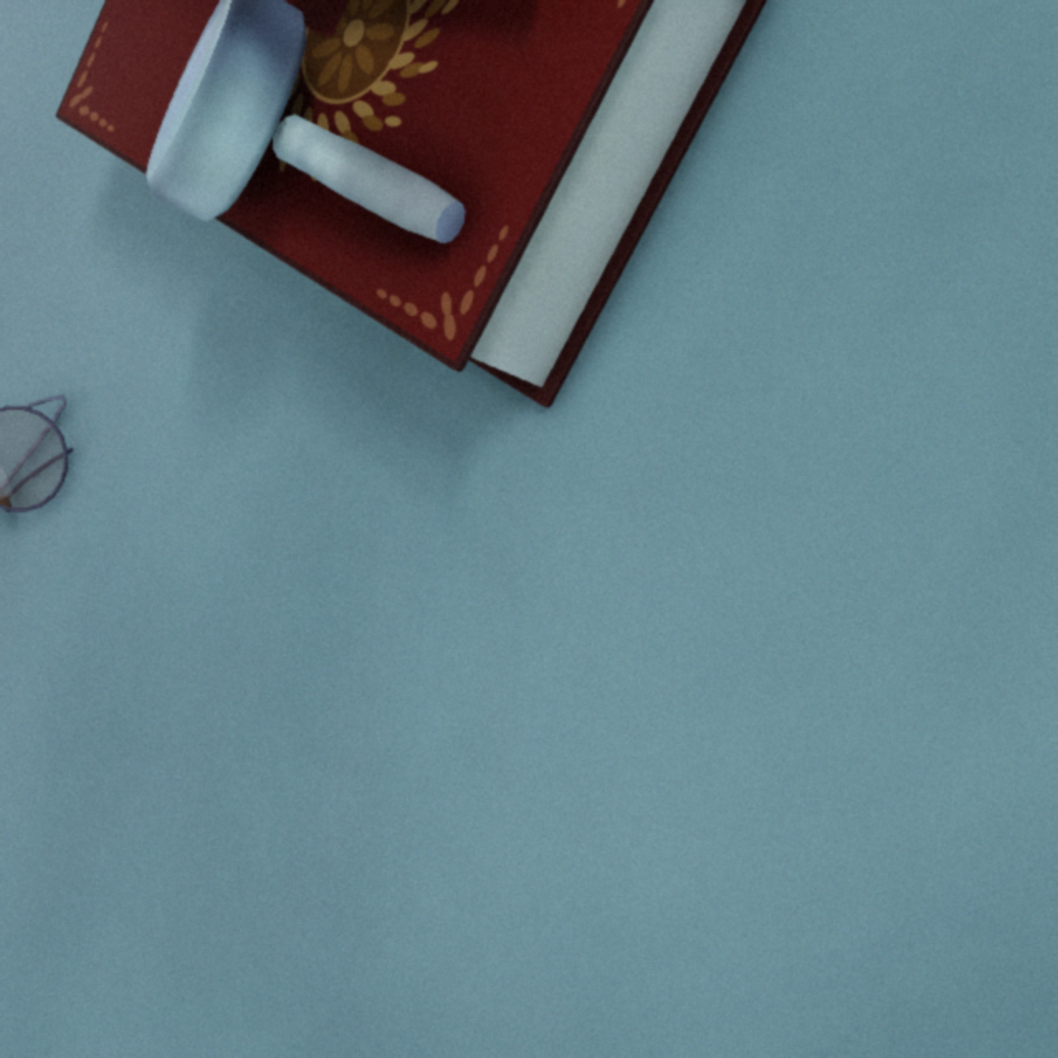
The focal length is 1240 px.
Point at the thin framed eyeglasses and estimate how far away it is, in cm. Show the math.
Pixel: (35, 443)
Edges: (37, 400), (37, 508)
Span in pixels = 508 - 400 = 108 px
True span ≈ 5.1 cm
Depth = focal length × true span / span in pixels = 1240 × 5.1 / 108 = 58.6 cm
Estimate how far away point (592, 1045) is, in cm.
37.7
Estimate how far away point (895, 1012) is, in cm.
32.7
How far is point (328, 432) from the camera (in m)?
0.48
